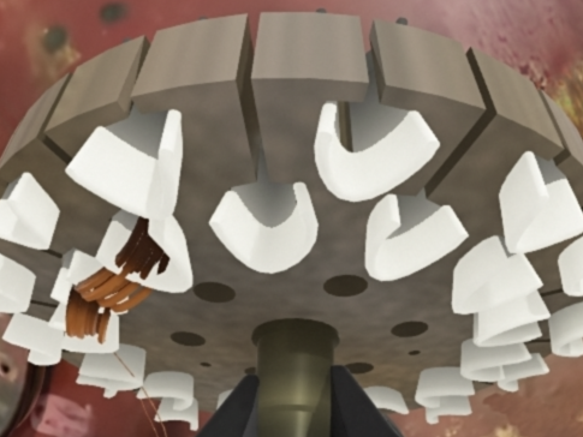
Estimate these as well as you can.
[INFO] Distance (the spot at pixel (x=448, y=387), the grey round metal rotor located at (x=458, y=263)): 5.2 cm
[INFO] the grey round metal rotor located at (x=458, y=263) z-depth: 8.9 cm
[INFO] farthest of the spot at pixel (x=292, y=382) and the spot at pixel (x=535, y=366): the spot at pixel (x=535, y=366)
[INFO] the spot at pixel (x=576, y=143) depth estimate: 7.4 cm
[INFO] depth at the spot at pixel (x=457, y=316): 10.6 cm
